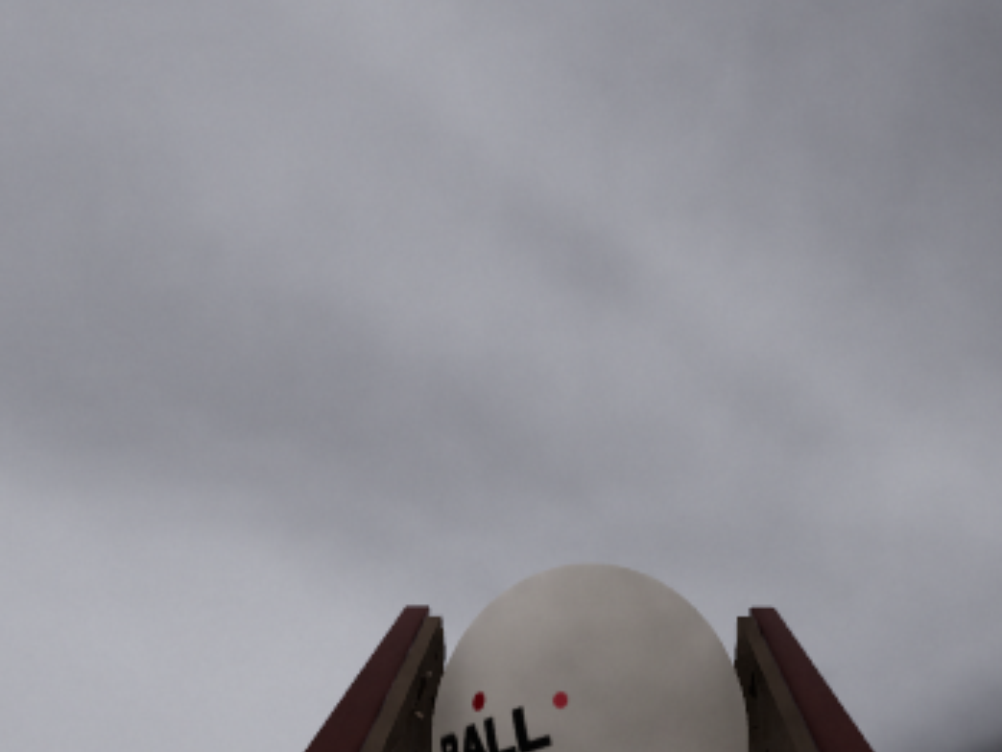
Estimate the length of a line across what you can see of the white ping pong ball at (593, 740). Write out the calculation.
Physical size ≈ 3.7 cm
Edges: (432, 740), (748, 740)
Apparent size = 748 − 432 = 316 px
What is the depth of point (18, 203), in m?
0.137
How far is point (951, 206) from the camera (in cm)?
13.7
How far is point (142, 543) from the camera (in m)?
0.180
